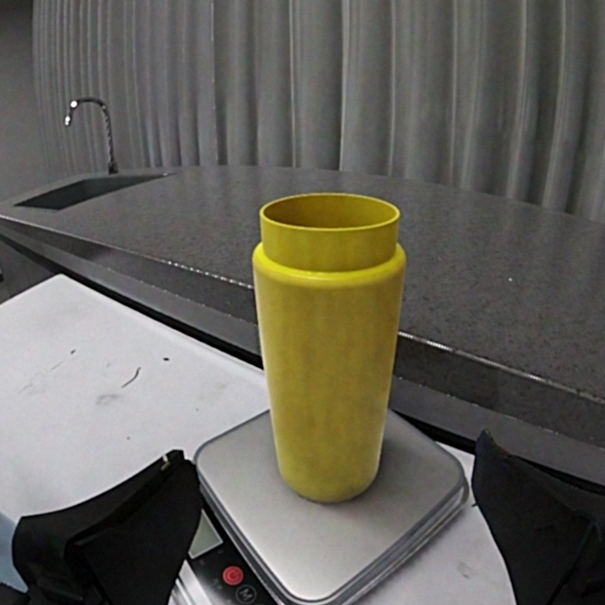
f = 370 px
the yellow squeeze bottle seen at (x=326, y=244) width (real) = 2 inches
